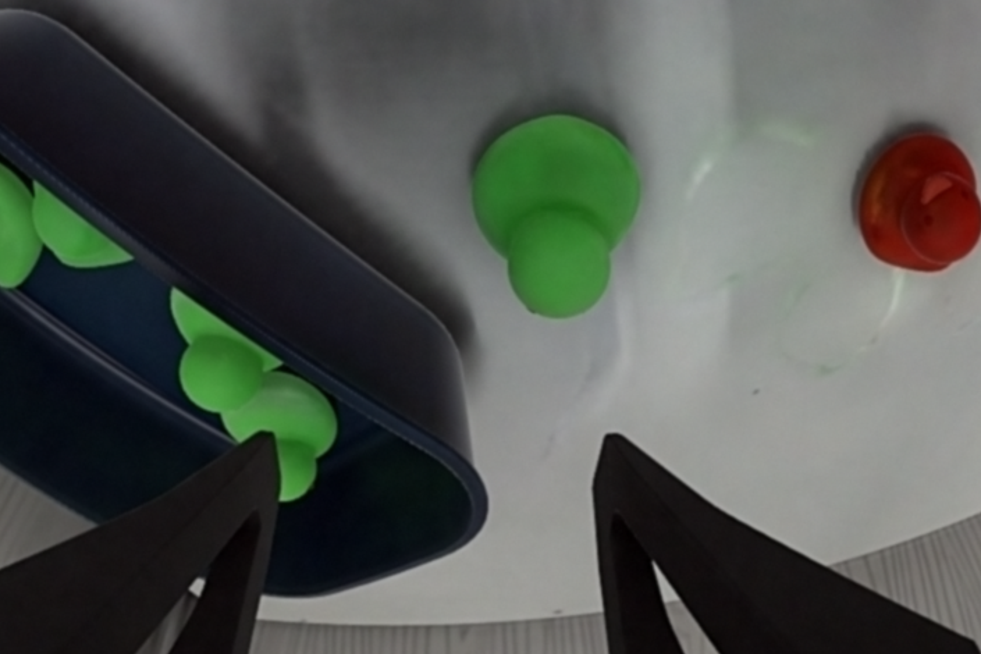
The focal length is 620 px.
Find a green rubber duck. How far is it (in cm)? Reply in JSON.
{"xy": [548, 209], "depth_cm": 16.3}
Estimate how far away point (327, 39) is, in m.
0.163
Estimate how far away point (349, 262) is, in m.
0.189
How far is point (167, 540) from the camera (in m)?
0.063
